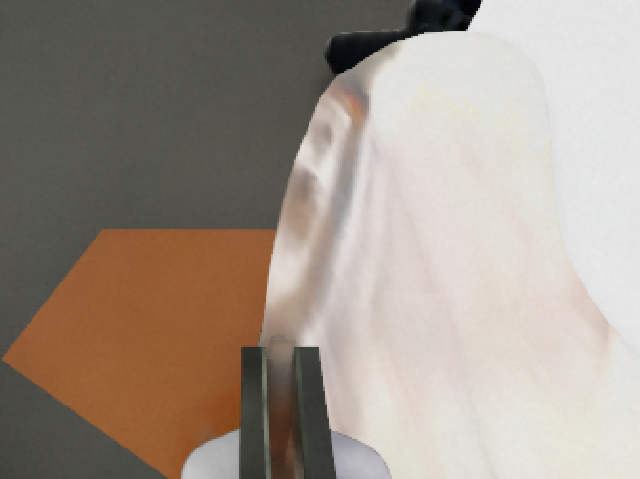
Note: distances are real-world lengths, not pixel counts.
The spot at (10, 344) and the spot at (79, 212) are 31.9cm apart.
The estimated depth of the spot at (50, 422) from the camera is 74.7cm.
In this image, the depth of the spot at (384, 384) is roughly 17.5cm.
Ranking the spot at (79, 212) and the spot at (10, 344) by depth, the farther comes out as the spot at (79, 212).
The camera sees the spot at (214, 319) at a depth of 85.8cm.
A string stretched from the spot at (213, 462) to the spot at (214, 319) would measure 80.1cm.
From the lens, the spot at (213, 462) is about 9.1cm away.
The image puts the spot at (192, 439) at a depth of 75.9cm.
